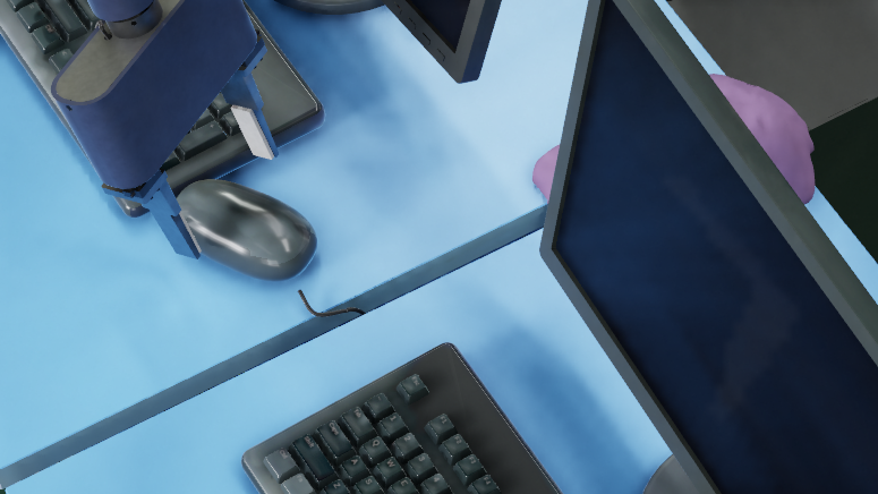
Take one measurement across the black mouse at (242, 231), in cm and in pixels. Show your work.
Real span ≈ 5.8 cm
Opposite edges: (227, 267), (260, 192)
Span in the image = sqrt((260 - 227)^2 + (267 - 192)^2) = 82 px
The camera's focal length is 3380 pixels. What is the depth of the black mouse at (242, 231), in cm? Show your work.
Depth = focal length * real span / span in the image = 3380 * 5.8 / 82 = 239.1 cm
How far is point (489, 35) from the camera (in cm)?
233.2
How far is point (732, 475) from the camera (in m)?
2.124
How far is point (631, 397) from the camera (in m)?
2.294
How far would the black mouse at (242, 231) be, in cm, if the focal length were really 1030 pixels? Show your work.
Depth = focal length * real span / span in the image = 1030 * 5.8 / 82 = 72.9 cm
